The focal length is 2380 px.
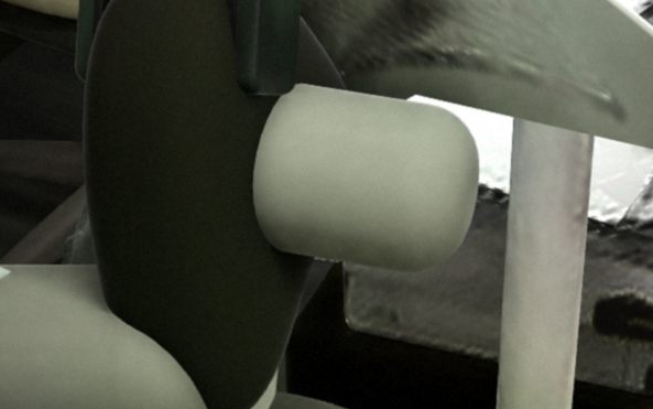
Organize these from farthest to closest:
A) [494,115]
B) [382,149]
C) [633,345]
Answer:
[494,115]
[633,345]
[382,149]

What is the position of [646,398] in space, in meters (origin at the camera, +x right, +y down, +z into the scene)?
(0.230, 0.139, 1.711)

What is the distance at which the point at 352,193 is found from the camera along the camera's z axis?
0.485m

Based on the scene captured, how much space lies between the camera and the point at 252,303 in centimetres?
49.9

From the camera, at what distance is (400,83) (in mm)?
528

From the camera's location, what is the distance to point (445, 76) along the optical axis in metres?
0.515

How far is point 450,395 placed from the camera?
1753mm

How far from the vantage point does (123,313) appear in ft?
1.638

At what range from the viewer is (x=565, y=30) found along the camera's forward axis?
0.479 meters

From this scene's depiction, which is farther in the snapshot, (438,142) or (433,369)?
(433,369)

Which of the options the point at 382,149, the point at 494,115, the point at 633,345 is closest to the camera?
the point at 382,149

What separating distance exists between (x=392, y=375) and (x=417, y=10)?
1264 millimetres

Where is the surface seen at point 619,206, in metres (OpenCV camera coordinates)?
(0.212, 0.002, 1.728)

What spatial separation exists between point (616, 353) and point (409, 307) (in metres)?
0.157

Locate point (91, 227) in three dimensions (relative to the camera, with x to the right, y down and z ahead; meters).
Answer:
(-0.049, 0.005, 0.496)

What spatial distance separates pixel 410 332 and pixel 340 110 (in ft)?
4.178

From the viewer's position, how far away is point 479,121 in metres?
1.824

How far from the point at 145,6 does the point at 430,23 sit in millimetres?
65

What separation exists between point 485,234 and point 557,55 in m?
1.269

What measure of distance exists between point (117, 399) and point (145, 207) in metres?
0.044

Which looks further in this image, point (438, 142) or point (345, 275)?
point (345, 275)

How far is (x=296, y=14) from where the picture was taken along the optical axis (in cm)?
49.6

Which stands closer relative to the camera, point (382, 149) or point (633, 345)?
point (382, 149)
